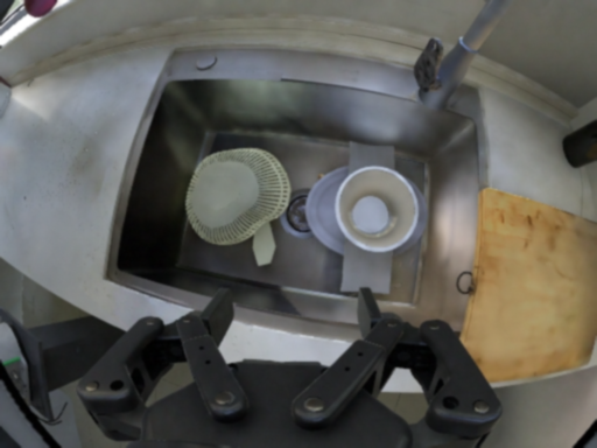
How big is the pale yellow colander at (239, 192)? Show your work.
Physical size ≈ 20.0 cm
Edges: (224, 244), (252, 148)
Size in pixels = sqrt((252 - 224)^2 + (244 - 148)^2) = 100 px
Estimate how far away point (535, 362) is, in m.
0.28
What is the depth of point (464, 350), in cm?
7.9
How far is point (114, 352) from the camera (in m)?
0.08
